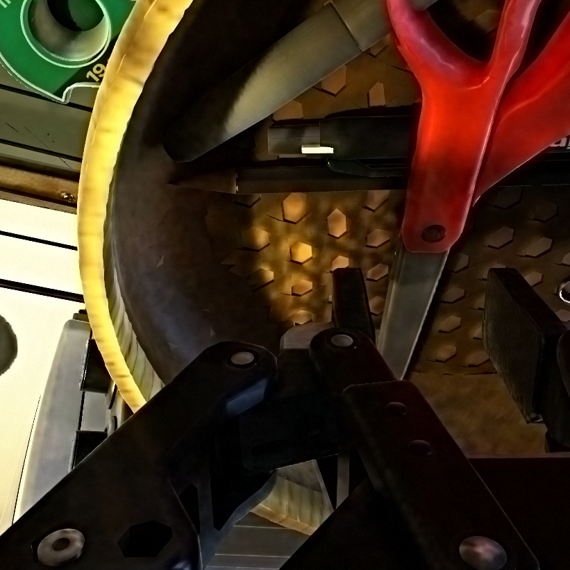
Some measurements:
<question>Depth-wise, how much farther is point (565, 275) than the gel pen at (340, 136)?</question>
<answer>0.061 metres</answer>
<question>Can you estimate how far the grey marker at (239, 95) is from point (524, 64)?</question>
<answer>0.075 metres</answer>
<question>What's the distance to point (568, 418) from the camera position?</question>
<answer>0.128 metres</answer>
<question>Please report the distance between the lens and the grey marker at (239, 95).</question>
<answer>0.148 metres</answer>
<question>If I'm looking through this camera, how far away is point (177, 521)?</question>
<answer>0.083 metres</answer>
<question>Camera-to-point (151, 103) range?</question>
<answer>0.150 metres</answer>
